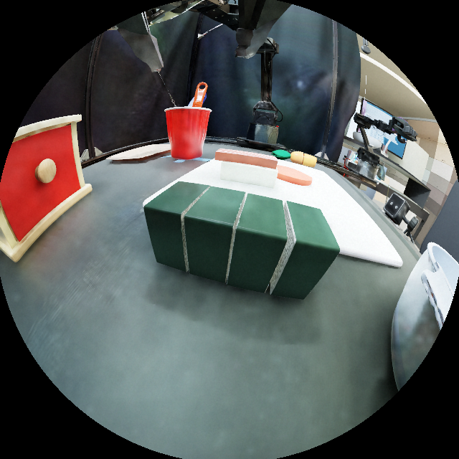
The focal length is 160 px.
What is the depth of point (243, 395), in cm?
3.8
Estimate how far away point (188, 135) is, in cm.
26.7
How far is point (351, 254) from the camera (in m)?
0.106
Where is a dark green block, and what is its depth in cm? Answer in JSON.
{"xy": [265, 239], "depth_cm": 5.9}
